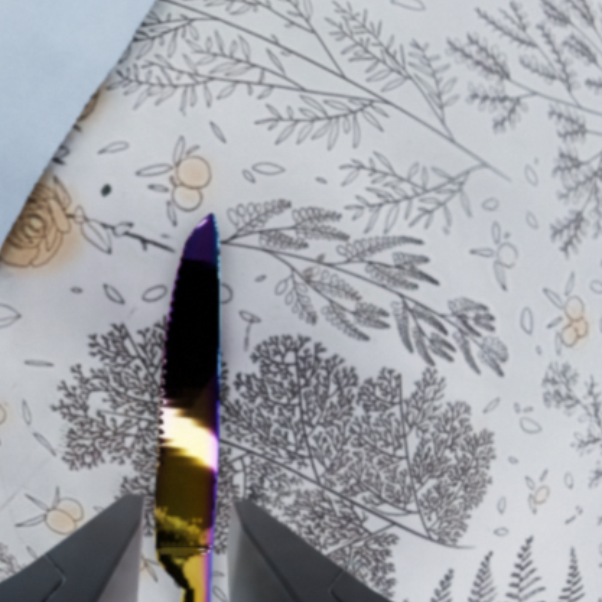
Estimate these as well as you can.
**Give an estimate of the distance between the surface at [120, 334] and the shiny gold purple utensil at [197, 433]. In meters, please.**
about 0.039 metres

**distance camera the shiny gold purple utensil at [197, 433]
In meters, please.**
about 0.164 metres

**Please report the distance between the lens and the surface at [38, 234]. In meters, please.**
about 0.150 metres

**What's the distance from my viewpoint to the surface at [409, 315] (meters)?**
about 0.178 metres

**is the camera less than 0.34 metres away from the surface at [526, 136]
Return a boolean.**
true

